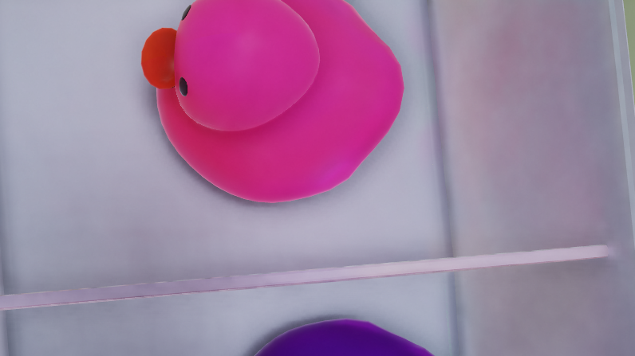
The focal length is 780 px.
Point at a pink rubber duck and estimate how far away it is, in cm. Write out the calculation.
Location: (274, 134)
Endpoints: (157, 101), (401, 101)
Size in the image = 401 - 157 = 244 px
Physical size ≈ 5.2 cm
Distance = focal length × physical size / size in the image = 780 × 5.2 / 244 = 16.6 cm
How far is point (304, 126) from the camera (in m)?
0.161
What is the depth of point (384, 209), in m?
0.188
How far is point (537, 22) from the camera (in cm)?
13.7
